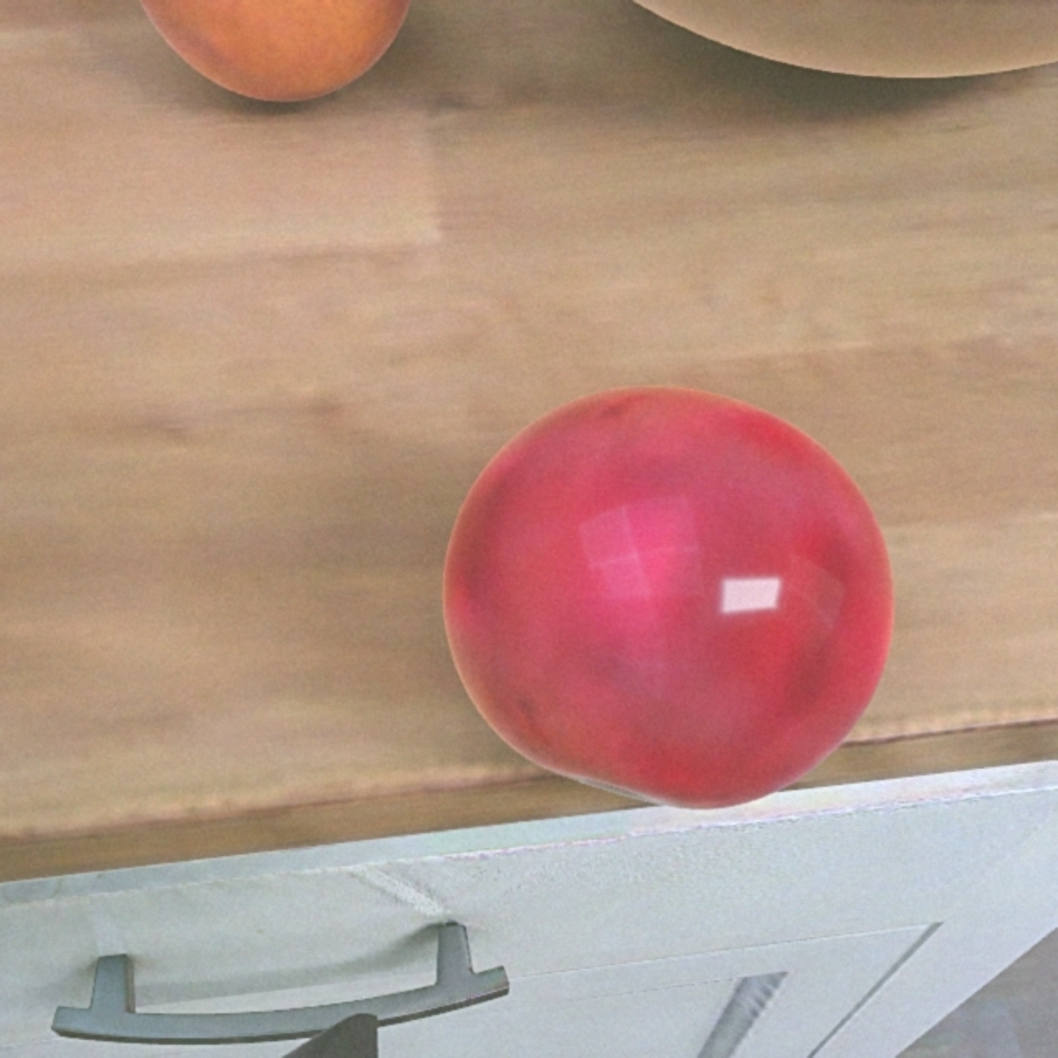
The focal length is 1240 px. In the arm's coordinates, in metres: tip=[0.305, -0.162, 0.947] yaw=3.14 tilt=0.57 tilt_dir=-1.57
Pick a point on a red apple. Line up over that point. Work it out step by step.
Red apple: pixel (571, 562)
Going straight down, the gripper lands: below the image
Error right in the image ≈ -0.018 m
Error up in the image ≈ 0.071 m
Image right, in the arm's axes = (cos(yaw), sin(yaw)) = (cos(3.14), sin(3.14)) = (-1.000, 0.002)
Image up, in the arm's axes = (-sin(yaw), cos(yaw)) = (-0.002, -1.000)
Move = error right · image right + error up · image up = -0.018 · (-1.000, 0.002) + 0.071 · (-0.002, -1.000) = (0.018, -0.071) m
Target = tip + move = (0.305, -0.162) + (0.018, -0.071) = (0.323, -0.233) m
Length of the move = √(0.018² + (-0.071)²) = 0.073 m
Lined up before the move (within 0.02 m)? 0.073 ≥ 0.02, so no
